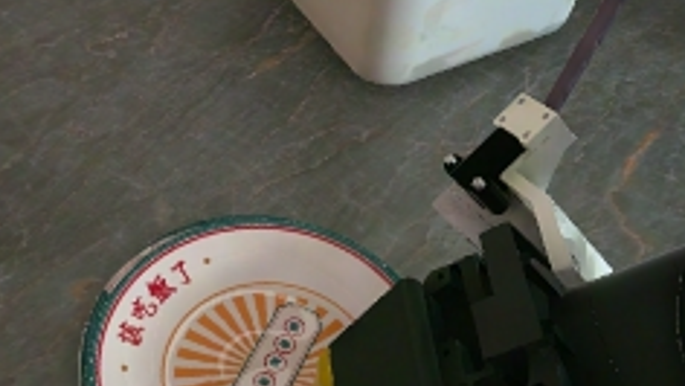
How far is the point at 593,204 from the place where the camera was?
55.7 centimetres

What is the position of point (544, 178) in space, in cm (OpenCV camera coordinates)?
(7.1, -0.5, 31.0)

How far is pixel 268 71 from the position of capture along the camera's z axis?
2.027 feet

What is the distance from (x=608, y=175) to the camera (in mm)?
575

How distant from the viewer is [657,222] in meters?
0.552

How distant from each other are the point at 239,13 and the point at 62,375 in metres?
0.347

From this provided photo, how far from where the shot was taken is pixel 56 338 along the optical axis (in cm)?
45.2

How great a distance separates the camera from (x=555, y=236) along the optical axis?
273 mm

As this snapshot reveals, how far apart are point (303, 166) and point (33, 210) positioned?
18.6 cm

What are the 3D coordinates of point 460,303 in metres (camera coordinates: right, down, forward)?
(0.036, 0.035, 0.267)

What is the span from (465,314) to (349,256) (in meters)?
0.207

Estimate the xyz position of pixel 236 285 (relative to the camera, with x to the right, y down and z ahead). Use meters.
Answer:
(-0.061, 0.054, 0.460)

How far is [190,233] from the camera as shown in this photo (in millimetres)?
465

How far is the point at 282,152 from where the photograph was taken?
22.21 inches

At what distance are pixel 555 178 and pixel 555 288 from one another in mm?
320

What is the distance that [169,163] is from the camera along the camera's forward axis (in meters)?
0.548
